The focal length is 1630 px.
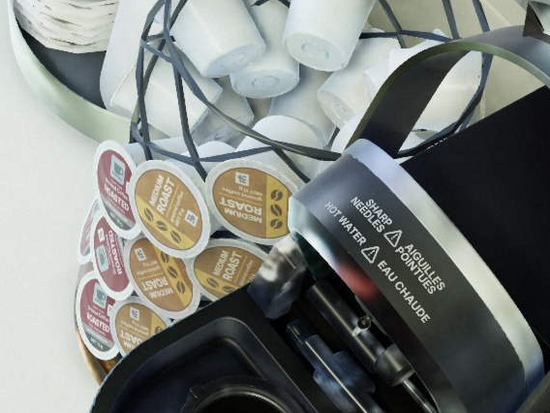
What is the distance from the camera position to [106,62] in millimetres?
1032

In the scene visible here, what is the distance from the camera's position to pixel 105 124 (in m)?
1.023

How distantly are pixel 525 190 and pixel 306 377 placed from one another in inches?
4.66

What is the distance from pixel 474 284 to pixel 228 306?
14.1 centimetres

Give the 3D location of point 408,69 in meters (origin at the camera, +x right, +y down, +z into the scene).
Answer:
(0.048, -0.049, 0.585)

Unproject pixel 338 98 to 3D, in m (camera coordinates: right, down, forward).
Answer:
(0.034, -0.057, 0.869)

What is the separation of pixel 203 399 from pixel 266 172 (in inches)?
5.67

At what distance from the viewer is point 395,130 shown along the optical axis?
0.626 meters

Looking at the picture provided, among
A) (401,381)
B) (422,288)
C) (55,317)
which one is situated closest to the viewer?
(422,288)

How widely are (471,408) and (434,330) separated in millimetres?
40

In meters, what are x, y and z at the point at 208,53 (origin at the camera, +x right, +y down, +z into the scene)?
(-0.034, -0.078, 0.834)

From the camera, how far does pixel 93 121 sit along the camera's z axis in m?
1.026

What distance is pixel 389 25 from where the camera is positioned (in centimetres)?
113.2

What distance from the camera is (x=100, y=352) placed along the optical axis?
3.032 feet

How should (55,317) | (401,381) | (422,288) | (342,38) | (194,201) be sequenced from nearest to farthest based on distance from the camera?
(422,288) < (401,381) < (194,201) < (342,38) < (55,317)

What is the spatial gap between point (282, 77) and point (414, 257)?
0.351 meters

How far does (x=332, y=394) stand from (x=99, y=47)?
497mm

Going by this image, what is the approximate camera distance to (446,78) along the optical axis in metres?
0.786

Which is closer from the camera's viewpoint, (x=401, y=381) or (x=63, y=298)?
(x=401, y=381)

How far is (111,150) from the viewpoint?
0.815 metres

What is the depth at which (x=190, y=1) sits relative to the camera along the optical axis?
83.6 centimetres

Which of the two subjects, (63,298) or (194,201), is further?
(63,298)

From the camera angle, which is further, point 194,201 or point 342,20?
point 342,20
